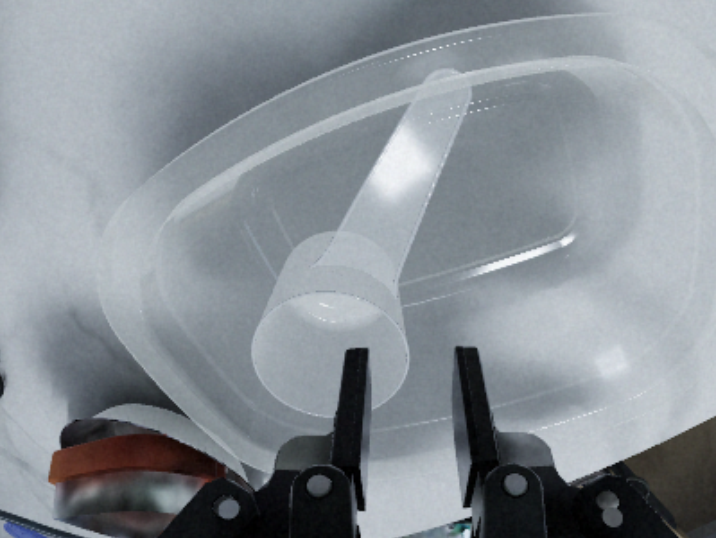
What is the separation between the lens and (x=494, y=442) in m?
0.085

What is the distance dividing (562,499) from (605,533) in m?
0.013

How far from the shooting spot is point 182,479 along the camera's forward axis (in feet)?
0.658

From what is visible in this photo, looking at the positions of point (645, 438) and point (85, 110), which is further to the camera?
point (645, 438)

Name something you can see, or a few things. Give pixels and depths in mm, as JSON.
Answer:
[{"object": "measuring spoon", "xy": [334, 275], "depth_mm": 123}]

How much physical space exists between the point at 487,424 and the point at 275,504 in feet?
0.158

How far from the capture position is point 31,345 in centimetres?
20.8

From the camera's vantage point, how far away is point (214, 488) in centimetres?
7.7

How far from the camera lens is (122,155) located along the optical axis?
14.6 centimetres

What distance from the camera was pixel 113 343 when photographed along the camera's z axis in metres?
0.200

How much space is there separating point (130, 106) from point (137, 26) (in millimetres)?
29

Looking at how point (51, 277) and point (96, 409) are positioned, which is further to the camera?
point (96, 409)

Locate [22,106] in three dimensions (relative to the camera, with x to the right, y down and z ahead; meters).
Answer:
(-0.132, -0.068, 0.134)

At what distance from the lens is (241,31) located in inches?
4.79

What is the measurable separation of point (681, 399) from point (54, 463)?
1.196 feet

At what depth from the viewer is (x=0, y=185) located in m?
0.153

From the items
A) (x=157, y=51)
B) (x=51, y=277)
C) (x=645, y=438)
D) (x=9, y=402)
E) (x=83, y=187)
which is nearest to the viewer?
(x=157, y=51)

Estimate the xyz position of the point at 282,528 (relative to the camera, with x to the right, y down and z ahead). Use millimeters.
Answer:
(-16, 49, 75)
